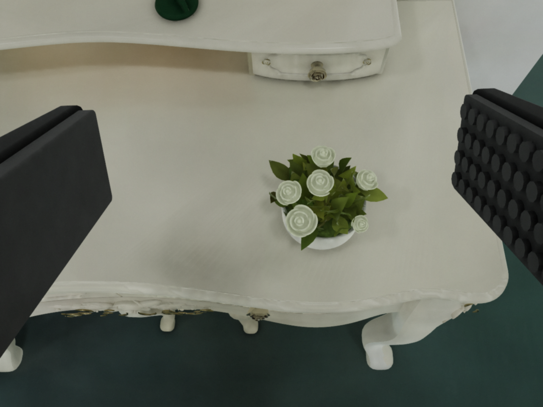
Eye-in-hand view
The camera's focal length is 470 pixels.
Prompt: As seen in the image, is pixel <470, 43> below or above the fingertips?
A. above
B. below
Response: A. above

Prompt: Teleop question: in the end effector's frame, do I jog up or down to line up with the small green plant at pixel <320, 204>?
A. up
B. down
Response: B. down

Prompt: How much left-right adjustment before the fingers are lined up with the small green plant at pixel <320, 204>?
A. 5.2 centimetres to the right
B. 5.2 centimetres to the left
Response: A. 5.2 centimetres to the right

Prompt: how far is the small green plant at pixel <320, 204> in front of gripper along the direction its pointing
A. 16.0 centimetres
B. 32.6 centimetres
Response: B. 32.6 centimetres

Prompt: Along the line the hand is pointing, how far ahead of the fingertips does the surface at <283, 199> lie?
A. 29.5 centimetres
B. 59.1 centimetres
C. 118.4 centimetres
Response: A. 29.5 centimetres

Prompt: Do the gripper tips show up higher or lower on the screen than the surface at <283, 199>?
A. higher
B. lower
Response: A. higher

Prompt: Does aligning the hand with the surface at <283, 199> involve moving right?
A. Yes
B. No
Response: A. Yes

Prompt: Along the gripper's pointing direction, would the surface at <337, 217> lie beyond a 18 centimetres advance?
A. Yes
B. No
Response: A. Yes

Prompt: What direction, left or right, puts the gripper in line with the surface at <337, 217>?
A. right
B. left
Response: A. right

